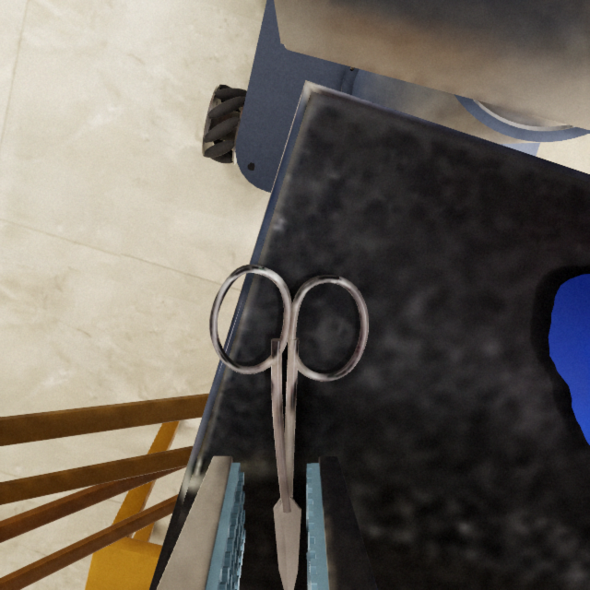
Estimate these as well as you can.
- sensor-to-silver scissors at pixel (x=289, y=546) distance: 17 centimeters
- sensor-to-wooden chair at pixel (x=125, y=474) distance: 56 centimeters
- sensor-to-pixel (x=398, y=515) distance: 17 centimeters
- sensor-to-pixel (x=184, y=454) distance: 60 centimeters
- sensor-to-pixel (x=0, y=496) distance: 48 centimeters
